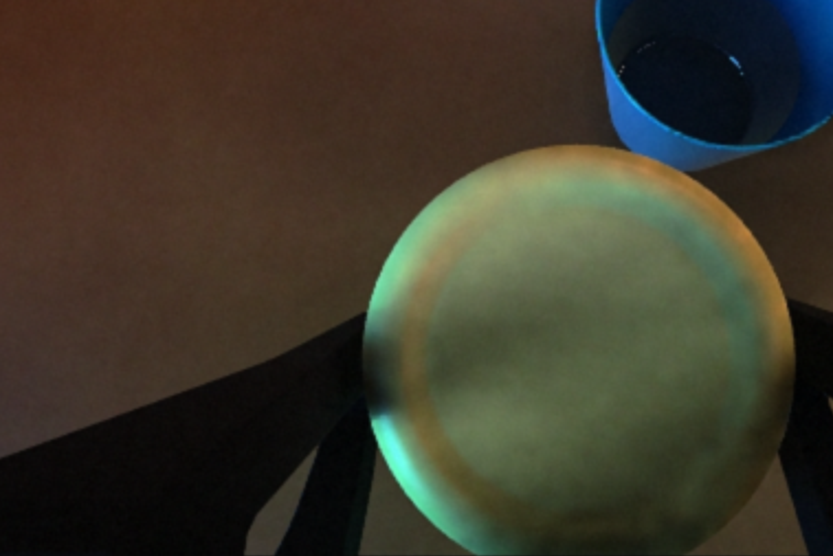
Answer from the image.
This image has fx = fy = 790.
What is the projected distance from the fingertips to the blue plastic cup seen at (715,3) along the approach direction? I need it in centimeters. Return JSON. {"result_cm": 16.3}
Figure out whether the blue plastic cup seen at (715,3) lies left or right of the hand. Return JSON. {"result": "right"}
